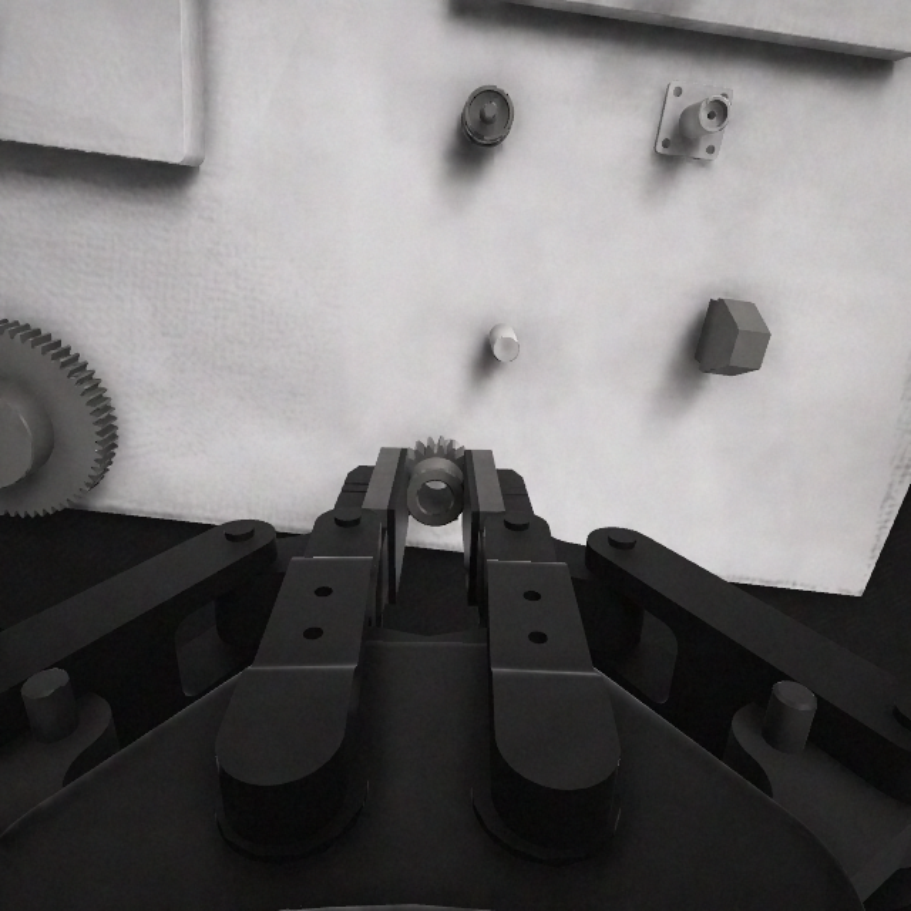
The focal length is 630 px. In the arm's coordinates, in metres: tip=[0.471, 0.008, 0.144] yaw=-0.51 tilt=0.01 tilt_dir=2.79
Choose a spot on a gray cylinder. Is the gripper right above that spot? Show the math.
Gray cylinder: at (493, 120)
Going straight down, the gripper lands at: (440, 425)
Offset right in the image ≈ 0.011 m
Offset up in the image ≈ 0.086 m
Image right, in the arm's axes = (cos(yaw), sin(yaw)) = (cos(-0.51), sin(-0.51)) = (0.873, -0.488)
Image up, in the arm's axes = (-sin(yaw), cos(yaw)) = (0.488, 0.873)
Move = offset right × image right + offset up × image up = 0.011 × (0.873, -0.488) + 0.086 × (0.488, 0.873) = (0.052, 0.070) m
Target = tip + move = (0.471, 0.008) + (0.052, 0.070) = (0.523, 0.078) m
Distance to move = √(0.052² + 0.070²) = 0.087 m
Lined up (within 0.02 m)? 0.087 ≥ 0.02, so no
